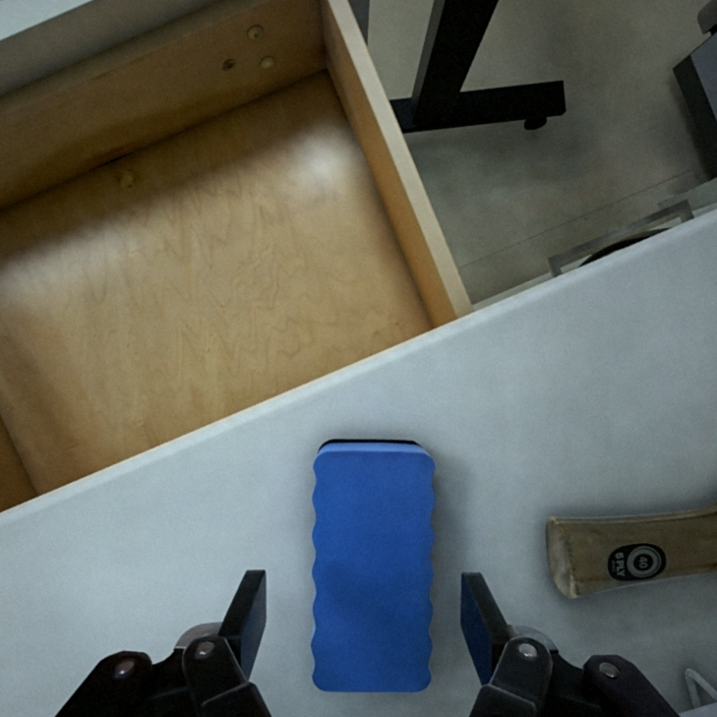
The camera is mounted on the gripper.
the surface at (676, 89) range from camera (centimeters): 104.6
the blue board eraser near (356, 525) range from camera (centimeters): 18.7
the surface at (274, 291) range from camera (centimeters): 36.7
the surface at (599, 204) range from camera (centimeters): 105.6
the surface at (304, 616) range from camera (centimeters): 21.2
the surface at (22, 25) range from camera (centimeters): 23.7
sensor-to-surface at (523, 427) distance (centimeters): 20.9
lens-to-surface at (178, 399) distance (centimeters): 37.1
